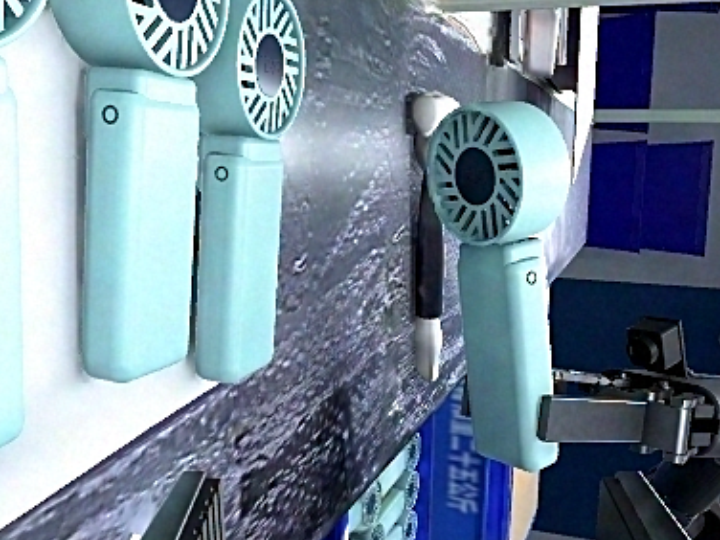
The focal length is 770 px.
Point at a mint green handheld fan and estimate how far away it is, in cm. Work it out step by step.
Pixel: (495, 297)
Opposite edges: (498, 101), (498, 461)
Apparent span = 461 - 101 = 360 px
Physical span ≈ 17.4 cm
Depth = focal length * physical span / apparent span = 770 * 17.4 / 360 = 37.2 cm
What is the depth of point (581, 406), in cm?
37.0
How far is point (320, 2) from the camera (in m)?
0.47
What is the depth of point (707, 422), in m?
0.43
